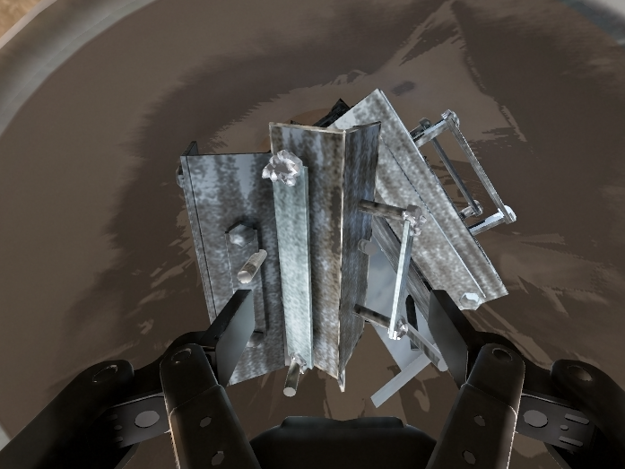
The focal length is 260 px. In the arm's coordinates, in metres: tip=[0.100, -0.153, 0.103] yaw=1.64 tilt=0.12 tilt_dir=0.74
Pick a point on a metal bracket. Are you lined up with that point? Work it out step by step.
Metal bracket: at (403, 182)
Going straight down, the gripper lands at: (340, 279)
Gap right in the picture ≈ 0.044 m
Gap up in the picture ≈ 0.051 m
Picture right, in the arm's axes = (cos(yaw), sin(yaw)) = (cos(1.64), sin(1.64)) = (-0.069, 0.998)
Picture up, in the arm's axes = (-sin(yaw), cos(yaw)) = (-0.998, -0.069)
Move = gap right × picture right + gap up × picture up = 0.044 × (-0.069, 0.998) + 0.051 × (-0.998, -0.069) = (-0.054, 0.040) m
Goal = tip + move = (0.100, -0.153) + (-0.054, 0.040) = (0.046, -0.113) m
Length of the move = √((-0.054)² + 0.040²) = 0.067 m
Lined up (within 0.02 m)? 0.067 ≥ 0.02, so no
